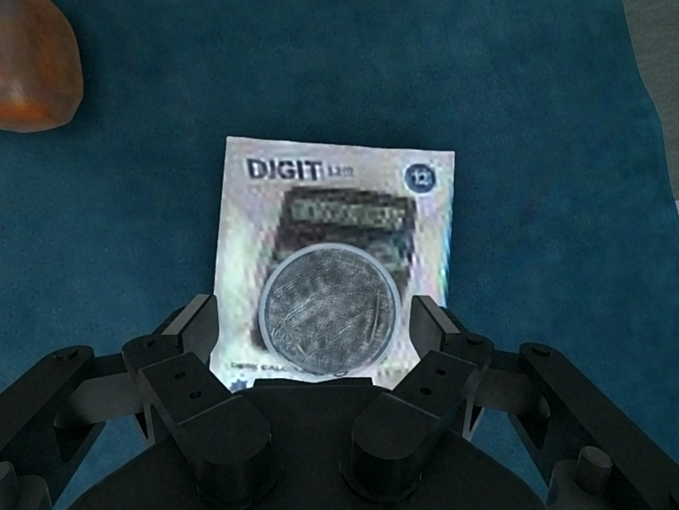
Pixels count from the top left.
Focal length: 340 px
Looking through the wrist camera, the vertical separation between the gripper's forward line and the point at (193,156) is 69 mm up.
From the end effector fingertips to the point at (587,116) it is 216 mm.
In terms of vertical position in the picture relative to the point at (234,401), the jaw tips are further up.
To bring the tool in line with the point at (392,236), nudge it right.
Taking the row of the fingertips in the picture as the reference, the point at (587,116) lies above it.
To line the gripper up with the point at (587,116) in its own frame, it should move 177 mm right and 94 mm up.
